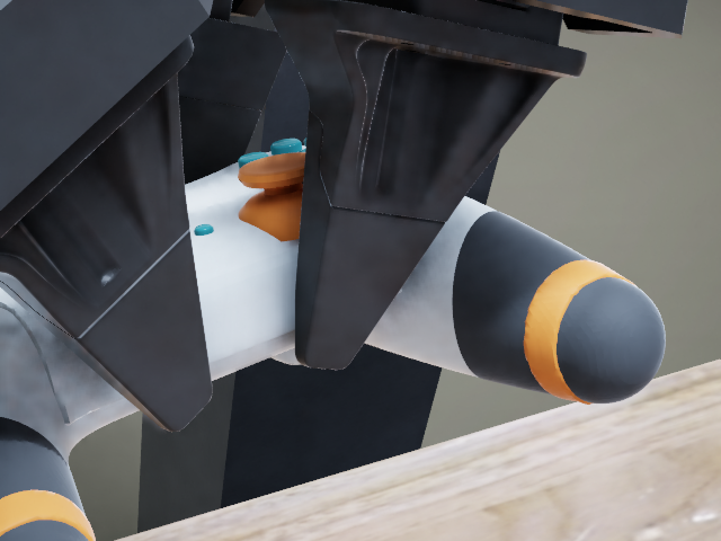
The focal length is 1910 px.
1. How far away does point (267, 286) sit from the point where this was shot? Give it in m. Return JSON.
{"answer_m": 0.378}
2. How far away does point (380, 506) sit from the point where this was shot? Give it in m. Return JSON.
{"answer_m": 0.698}
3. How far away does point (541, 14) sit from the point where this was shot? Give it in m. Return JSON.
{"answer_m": 0.362}
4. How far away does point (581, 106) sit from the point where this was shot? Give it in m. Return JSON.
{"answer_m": 2.016}
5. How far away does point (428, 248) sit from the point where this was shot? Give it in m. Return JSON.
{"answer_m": 0.397}
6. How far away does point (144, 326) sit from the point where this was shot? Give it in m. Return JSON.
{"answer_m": 0.332}
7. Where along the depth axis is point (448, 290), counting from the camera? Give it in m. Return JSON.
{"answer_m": 0.394}
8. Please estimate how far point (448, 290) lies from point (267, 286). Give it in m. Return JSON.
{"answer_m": 0.040}
